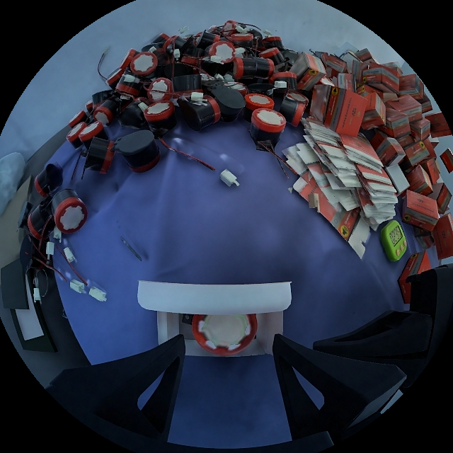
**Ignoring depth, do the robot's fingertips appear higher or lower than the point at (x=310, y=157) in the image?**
Lower.

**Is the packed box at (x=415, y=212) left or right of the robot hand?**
right

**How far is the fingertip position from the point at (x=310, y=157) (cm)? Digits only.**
24.8

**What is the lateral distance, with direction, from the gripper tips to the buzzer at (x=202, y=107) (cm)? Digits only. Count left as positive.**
3.6

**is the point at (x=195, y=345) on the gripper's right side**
Nope.

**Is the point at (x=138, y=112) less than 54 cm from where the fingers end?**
Yep.

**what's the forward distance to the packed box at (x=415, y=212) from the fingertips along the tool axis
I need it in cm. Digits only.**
8.3

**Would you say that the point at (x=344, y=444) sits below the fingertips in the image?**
Yep.

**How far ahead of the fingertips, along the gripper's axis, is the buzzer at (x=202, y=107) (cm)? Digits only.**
12.3

